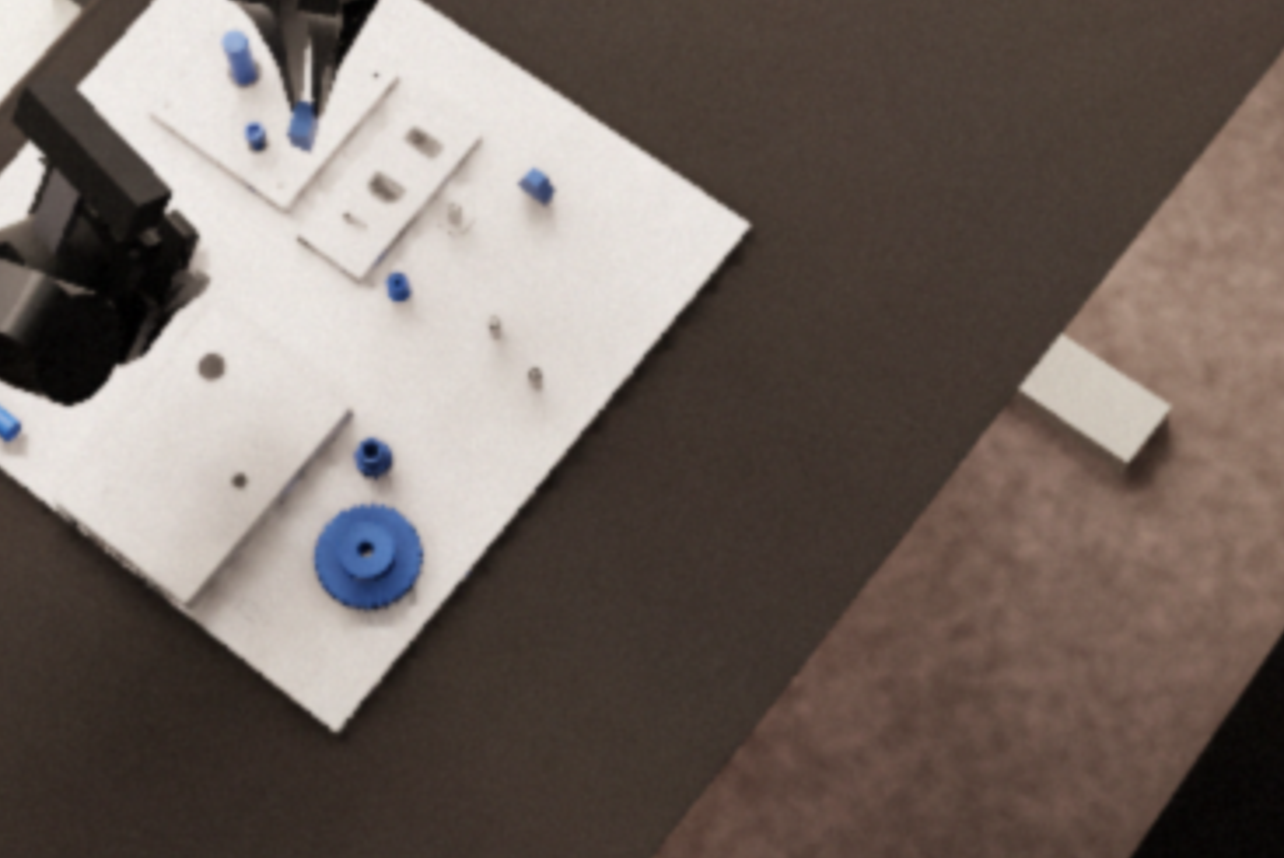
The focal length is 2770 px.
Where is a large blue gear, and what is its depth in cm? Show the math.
Pixel: (341, 579)
Edge pixels: (330, 595), (407, 518)
Size in pixels = √((407 − 330)² + (595 − 518)²) = 109 px
Physical size ≈ 6.2 cm
Distance = focal length × physical size ÷ size in pixels = 2770 × 6.2 ÷ 109 = 157.6 cm
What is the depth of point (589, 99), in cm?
166.8
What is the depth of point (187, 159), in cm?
168.3
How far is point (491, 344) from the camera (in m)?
1.618
